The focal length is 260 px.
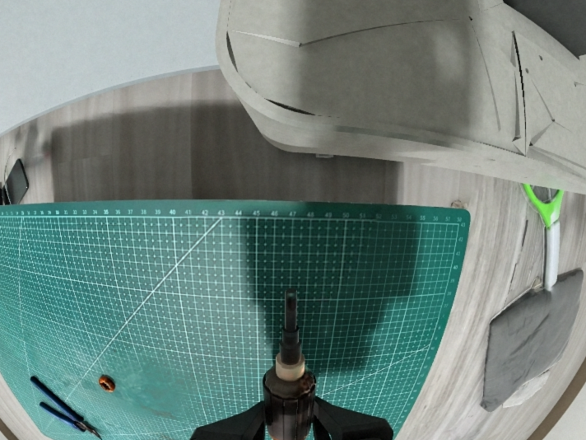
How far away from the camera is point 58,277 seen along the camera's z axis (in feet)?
0.473

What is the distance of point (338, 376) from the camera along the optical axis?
0.558 feet

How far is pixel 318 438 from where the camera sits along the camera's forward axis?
108 mm

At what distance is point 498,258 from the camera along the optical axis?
43.9cm

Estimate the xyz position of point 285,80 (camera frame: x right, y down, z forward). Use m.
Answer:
(-0.003, -0.063, 0.107)

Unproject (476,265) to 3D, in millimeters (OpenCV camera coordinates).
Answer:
(377, 92, 438)

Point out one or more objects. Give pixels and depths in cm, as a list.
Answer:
- motor armature (280,394): 11.1 cm
- blue handled cutting pliers (75,422): 18.3 cm
- grey cushion (526,354): 46.3 cm
- black slab (18,179): 34.3 cm

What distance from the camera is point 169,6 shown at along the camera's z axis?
292 millimetres

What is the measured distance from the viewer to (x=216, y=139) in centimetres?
36.9

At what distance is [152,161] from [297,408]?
39.6cm

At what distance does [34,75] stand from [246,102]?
0.602 meters

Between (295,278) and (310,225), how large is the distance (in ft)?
0.108

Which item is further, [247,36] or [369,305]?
[369,305]

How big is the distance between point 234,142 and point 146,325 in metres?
0.289

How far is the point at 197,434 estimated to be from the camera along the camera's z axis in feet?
0.220

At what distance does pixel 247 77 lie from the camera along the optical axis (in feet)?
0.348

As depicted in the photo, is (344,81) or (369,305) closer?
(344,81)

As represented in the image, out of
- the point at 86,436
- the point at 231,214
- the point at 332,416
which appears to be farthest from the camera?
the point at 86,436
